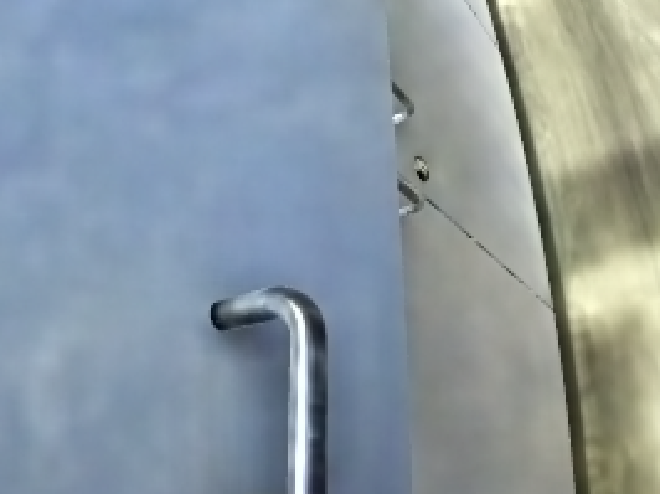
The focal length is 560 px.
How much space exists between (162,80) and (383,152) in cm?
10.4

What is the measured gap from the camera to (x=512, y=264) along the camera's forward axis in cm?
60.1

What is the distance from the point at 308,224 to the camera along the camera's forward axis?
0.508 ft

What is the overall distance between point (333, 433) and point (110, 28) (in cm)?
11.2

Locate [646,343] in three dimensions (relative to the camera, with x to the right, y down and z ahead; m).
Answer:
(0.444, 0.148, 0.695)

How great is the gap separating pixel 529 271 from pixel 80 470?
0.642m

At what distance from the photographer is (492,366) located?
1.546ft

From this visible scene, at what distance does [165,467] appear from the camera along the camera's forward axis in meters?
0.096

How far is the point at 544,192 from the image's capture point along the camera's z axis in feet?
2.889

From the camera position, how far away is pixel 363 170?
190 mm

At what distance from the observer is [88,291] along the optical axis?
9.3 centimetres

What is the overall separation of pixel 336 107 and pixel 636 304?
0.709 meters

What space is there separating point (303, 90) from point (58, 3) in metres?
0.087

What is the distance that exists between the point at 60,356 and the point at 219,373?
3.7 centimetres

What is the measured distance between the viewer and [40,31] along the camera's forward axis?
0.094 meters

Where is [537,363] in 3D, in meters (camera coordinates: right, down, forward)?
(0.230, 0.135, 0.588)

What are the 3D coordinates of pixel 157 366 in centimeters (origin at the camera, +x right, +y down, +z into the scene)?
(-3.3, 2.3, 10.2)

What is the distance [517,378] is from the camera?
20.43 inches
